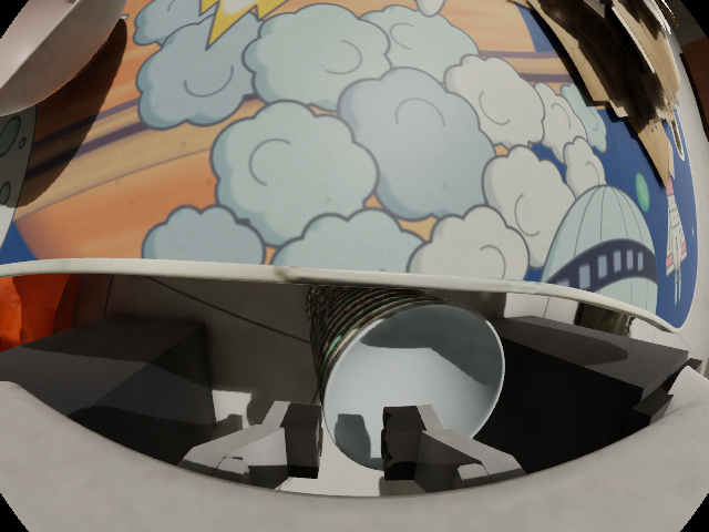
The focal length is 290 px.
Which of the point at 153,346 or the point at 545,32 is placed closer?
the point at 545,32

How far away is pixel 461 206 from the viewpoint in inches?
2.91

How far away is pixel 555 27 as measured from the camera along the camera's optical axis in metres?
0.08

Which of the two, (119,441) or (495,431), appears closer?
(119,441)

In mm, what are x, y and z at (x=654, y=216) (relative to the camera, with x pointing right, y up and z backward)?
(172, 28, -101)

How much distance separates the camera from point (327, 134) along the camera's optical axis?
67mm

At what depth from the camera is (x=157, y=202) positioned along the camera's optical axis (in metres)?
0.06

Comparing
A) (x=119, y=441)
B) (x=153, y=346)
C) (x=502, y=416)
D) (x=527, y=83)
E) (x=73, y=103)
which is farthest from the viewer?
(x=502, y=416)

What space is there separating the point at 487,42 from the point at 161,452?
30.8 centimetres

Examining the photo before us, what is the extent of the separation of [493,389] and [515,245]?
0.222 ft

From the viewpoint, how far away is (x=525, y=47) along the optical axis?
8.0cm

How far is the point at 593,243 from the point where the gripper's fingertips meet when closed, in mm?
111

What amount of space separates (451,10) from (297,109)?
2.94 inches

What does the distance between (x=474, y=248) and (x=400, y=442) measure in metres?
0.06

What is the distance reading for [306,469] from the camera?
2.53 inches

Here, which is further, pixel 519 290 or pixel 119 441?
pixel 119 441

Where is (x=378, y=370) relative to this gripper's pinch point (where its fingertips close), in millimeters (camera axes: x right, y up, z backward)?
(11, 2, -42)

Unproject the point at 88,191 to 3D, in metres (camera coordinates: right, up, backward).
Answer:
(-0.074, 0.021, -0.054)

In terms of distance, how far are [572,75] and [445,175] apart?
0.10 metres

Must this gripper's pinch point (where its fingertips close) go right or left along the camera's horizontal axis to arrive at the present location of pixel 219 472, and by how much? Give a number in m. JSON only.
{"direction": "left", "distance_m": 0.025}

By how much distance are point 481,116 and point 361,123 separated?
0.04 meters

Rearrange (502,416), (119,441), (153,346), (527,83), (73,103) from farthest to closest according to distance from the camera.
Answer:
(502,416) > (153,346) > (119,441) > (527,83) > (73,103)

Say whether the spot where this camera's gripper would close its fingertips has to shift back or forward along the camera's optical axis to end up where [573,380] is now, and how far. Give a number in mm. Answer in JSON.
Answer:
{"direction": "forward", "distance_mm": 91}

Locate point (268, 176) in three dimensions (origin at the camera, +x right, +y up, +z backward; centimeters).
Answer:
(-2.0, 2.1, -6.5)

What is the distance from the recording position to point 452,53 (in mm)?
73

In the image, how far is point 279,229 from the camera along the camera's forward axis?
6.5 cm

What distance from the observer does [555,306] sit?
1.322ft
